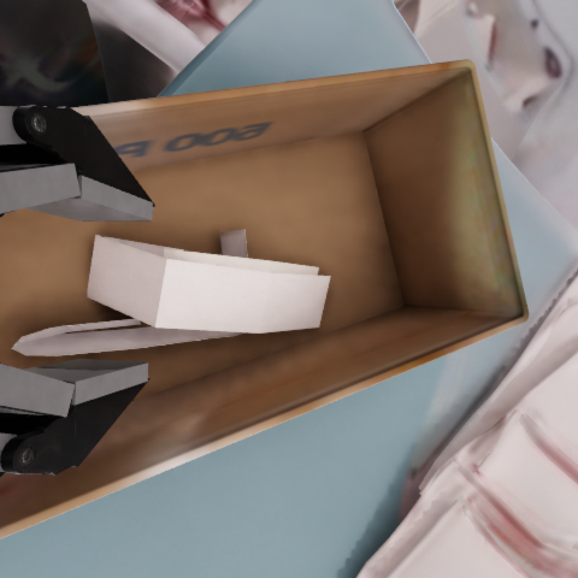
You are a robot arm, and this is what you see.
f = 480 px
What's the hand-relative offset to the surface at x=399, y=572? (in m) 0.09 metres right, 0.18 metres down, 0.17 metres forward
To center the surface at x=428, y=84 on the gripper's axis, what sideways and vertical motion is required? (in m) 0.11 metres right, 0.11 metres up
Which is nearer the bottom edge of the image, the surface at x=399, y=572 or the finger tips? the surface at x=399, y=572
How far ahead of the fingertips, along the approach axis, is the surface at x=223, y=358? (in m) 0.13 metres
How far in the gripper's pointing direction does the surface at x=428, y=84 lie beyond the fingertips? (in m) 0.10 metres
